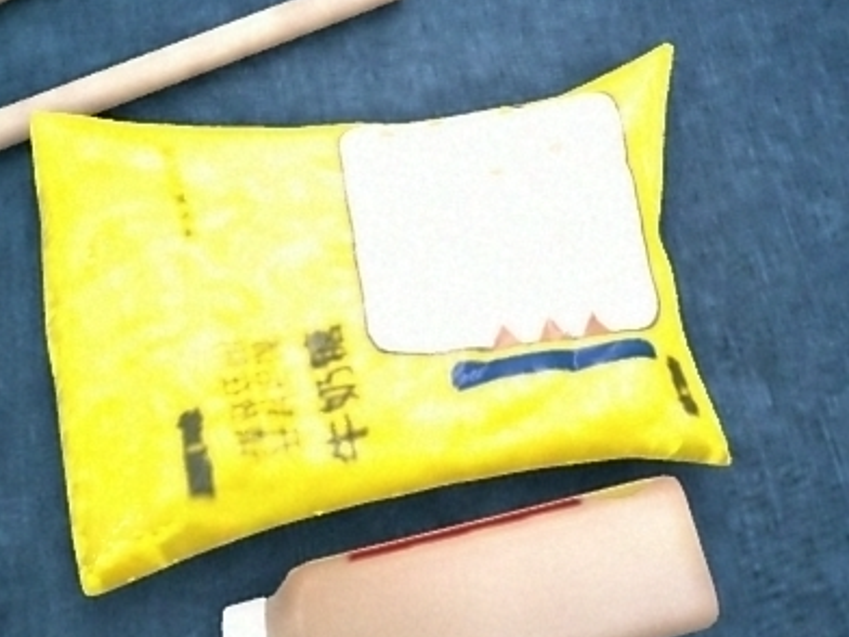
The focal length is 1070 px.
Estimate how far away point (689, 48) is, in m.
0.483
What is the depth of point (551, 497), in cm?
42.4
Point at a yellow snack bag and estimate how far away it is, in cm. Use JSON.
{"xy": [423, 274], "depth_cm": 39.3}
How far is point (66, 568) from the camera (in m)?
0.390
